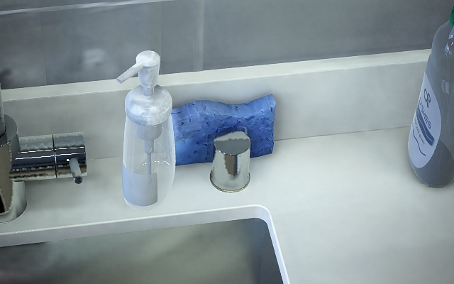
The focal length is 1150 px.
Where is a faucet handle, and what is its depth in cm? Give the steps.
Location: (71, 155)
Endpoints: (68, 132), (71, 176)
Size in the image = √((71 − 68)² + (176 − 132)²) = 44 px
Physical size ≈ 4.5 cm
Distance = focal length × physical size / size in the image = 1150 × 4.5 / 44 = 117.6 cm
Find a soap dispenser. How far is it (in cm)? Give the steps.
Location: (145, 192)
Endpoints: (124, 131), (172, 129)
Size in the image = √((172 − 124)² + (131 − 129)²) = 48 px
Physical size ≈ 5.1 cm
Distance = focal length × physical size / size in the image = 1150 × 5.1 / 48 = 122.2 cm
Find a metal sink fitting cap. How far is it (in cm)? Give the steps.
Location: (235, 162)
Endpoints: (230, 129), (230, 192)
Size in the image = 192 − 129 = 63 px
Physical size ≈ 7.0 cm
Distance = focal length × physical size / size in the image = 1150 × 7.0 / 63 = 127.8 cm
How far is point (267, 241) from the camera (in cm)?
126.1
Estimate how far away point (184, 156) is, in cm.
126.3
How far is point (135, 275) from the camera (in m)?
1.284
